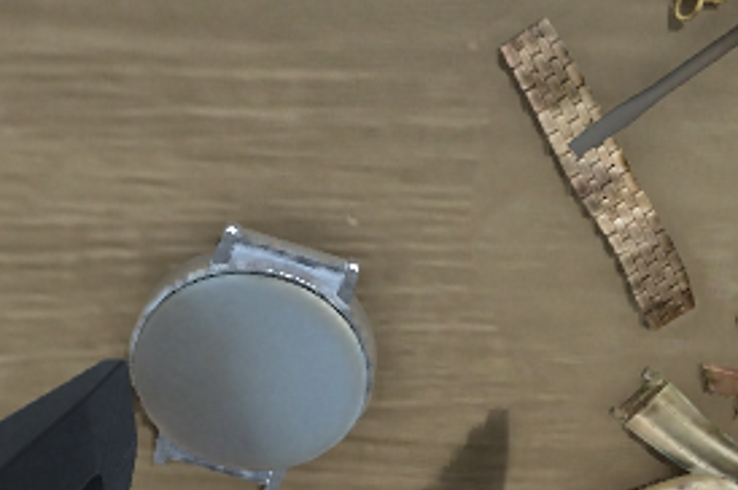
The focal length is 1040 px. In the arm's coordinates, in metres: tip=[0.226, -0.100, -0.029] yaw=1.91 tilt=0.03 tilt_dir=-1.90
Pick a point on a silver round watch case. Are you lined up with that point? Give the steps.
Silver round watch case: at (273, 372)
Spot straight below the gripper: (438, 176)
Offset right in the picture: about -0.031 m
Offset up in the picture: about -0.036 m
Picture right, in the arm's axes = (cos(yaw), sin(yaw)) = (cos(1.91), sin(1.91)) = (-0.333, 0.943)
Picture up, in the arm's axes = (-sin(yaw), cos(yaw)) = (-0.943, -0.333)
Move = offset right * picture right + offset up * picture up = -0.031 * (-0.333, 0.943) + (-0.036) * (-0.943, -0.333) = (0.044, -0.017) m
Target = tip + move = (0.226, -0.100) + (0.044, -0.017) = (0.270, -0.117) m
Distance to move = sqrt(0.044^2 + (-0.017)^2) = 0.047 m
Lined up (within 0.02 m)? 0.047 >= 0.02, so no
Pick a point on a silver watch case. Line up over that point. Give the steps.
Silver watch case: at (227, 254)
Spot straight below the gripper: (438, 176)
Offset right in the picture: about -0.038 m
Offset up in the picture: about -0.012 m
Picture right, in the arm's axes = (cos(yaw), sin(yaw)) = (cos(1.91), sin(1.91)) = (-0.333, 0.943)
Picture up, in the arm's axes = (-sin(yaw), cos(yaw)) = (-0.943, -0.333)
Move = offset right * picture right + offset up * picture up = -0.038 * (-0.333, 0.943) + (-0.012) * (-0.943, -0.333) = (0.024, -0.032) m
Target = tip + move = (0.226, -0.100) + (0.024, -0.032) = (0.250, -0.132) m
Distance to move = sqrt(0.024^2 + (-0.032)^2) = 0.040 m
Lined up before the move (within 0.02 m)? 0.040 >= 0.02, so no
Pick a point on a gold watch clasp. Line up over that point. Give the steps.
Gold watch clasp: at (701, 442)
Spot straight below the gripper: (438, 176)
Offset right in the picture: about 0.054 m
Offset up in the picture: about -0.056 m
Picture right, in the arm's axes = (cos(yaw), sin(yaw)) = (cos(1.91), sin(1.91)) = (-0.333, 0.943)
Picture up, in the arm's axes = (-sin(yaw), cos(yaw)) = (-0.943, -0.333)
Move = offset right * picture right + offset up * picture up = 0.054 * (-0.333, 0.943) + (-0.056) * (-0.943, -0.333) = (0.035, 0.070) m
Target = tip + move = (0.226, -0.100) + (0.035, 0.070) = (0.261, -0.030) m
Distance to move = sqrt(0.035^2 + 0.070^2) = 0.078 m
Lined up before the move (within 0.02 m)? 0.078 >= 0.02, so no
